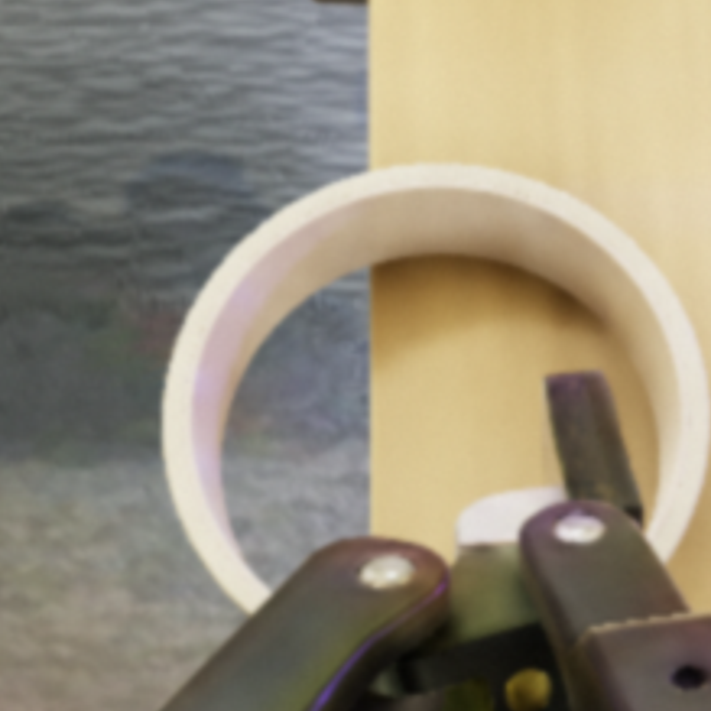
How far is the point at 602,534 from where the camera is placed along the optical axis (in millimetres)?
122

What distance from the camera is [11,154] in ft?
3.733

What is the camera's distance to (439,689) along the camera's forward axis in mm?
117

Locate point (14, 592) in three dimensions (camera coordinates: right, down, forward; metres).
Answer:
(-0.250, 0.176, 1.003)

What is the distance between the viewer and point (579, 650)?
102mm

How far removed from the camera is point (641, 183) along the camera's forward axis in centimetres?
24.7

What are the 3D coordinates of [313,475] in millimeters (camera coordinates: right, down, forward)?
(-31, 92, 1019)

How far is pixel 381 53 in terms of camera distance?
26.1cm

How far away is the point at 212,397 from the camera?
225 mm

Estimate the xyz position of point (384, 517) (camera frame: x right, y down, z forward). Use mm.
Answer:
(5, 28, 227)

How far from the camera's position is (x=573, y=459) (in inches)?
5.59

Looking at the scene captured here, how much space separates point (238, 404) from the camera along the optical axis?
3.427 feet
